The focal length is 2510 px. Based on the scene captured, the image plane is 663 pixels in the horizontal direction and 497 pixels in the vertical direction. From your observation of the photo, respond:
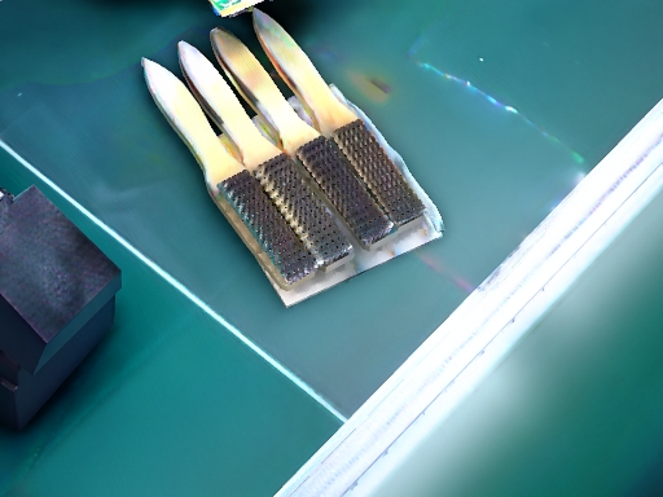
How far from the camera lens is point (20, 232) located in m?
1.47

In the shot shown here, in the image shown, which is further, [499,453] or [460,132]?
[460,132]

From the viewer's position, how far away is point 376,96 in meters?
1.72

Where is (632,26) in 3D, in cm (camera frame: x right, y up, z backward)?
(21.2, 15.6, -176.5)

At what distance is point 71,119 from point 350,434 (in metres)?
0.29

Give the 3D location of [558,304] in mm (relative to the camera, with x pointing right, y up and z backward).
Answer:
(150, -37, -1651)

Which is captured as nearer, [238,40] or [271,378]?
[271,378]

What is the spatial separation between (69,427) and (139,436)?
44 mm

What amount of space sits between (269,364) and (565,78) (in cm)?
30.6

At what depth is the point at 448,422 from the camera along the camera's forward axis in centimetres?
160.3

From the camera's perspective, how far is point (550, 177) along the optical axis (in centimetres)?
169.9

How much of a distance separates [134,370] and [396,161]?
233 millimetres

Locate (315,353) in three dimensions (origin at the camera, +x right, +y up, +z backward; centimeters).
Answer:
(-1.0, -6.8, -162.0)

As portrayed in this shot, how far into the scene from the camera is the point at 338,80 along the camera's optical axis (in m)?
1.72

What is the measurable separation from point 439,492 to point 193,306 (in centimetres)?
20.2

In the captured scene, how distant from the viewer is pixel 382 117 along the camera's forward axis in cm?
171.2

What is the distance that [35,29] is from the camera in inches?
67.86

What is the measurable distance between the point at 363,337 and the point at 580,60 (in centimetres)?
27.1

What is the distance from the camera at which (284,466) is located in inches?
62.19

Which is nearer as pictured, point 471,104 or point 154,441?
point 154,441

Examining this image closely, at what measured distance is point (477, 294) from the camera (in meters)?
1.64
